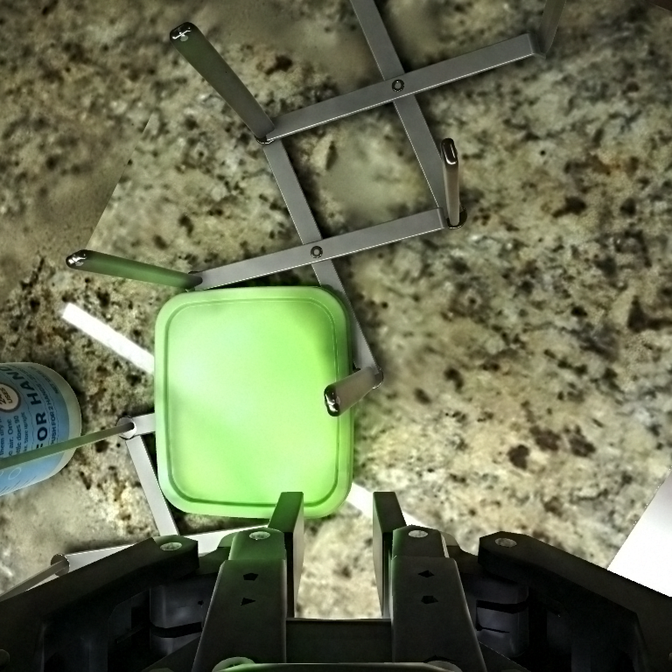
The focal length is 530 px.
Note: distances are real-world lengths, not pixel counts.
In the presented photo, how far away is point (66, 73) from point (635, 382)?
336mm

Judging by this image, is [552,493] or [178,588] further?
[552,493]

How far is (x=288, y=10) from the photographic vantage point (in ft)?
0.888

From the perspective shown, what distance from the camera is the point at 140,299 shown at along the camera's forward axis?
0.944 ft

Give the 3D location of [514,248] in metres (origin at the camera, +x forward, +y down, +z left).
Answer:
(0.249, -0.041, -0.083)

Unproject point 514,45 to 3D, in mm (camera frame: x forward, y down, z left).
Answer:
(238, -130, -80)

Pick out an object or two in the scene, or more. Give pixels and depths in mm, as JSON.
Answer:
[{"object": "metal dish rack", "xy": [269, 131], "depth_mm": 260}, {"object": "green lid", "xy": [213, 368], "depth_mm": 264}]

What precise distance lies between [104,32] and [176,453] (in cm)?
23.2

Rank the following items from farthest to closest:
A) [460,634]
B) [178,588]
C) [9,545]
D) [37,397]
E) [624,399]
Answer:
[9,545], [37,397], [624,399], [178,588], [460,634]

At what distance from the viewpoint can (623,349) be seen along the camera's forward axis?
0.239 m

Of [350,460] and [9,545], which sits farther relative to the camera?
[9,545]

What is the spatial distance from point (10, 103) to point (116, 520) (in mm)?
243

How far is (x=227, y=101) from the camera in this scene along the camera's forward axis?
222 mm

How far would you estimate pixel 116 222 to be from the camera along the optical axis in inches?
11.44

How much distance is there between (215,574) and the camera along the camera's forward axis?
4.46 inches

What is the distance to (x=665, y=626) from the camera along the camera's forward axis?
0.082 meters

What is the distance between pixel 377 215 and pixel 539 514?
16.1 cm

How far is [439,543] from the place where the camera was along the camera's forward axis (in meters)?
0.115
